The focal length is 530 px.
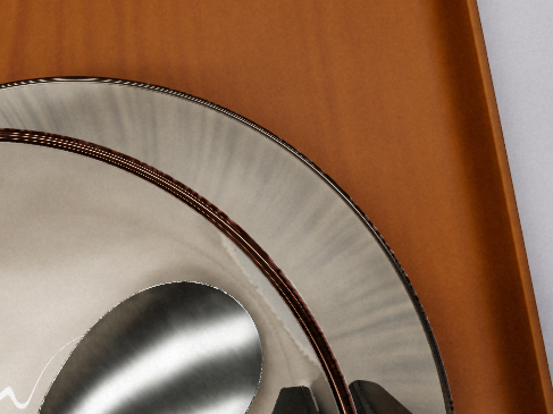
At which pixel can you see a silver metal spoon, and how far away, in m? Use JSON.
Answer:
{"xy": [143, 407], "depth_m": 0.110}

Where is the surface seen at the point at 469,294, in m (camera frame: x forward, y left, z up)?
(0.146, -0.053, -0.024)

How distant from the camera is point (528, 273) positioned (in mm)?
133

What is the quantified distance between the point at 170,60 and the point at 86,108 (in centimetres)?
3.6

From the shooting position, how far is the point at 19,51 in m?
0.162

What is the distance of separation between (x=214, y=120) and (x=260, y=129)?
0.040ft

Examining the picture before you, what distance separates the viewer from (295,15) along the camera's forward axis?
0.524ft

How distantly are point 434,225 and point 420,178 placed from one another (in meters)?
0.014

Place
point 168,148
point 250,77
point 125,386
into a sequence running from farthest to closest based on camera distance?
point 250,77 → point 168,148 → point 125,386

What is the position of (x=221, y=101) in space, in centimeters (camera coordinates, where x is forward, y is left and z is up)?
(15.7, 1.6, 3.1)

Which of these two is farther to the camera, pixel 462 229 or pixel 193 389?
pixel 462 229

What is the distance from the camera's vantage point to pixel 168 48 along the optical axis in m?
0.160

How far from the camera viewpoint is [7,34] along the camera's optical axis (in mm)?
163

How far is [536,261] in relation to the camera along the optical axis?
148mm

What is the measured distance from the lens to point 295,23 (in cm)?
15.9

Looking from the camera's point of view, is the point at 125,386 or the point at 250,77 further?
the point at 250,77

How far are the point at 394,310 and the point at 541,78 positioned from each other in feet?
0.276

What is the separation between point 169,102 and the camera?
5.02 inches
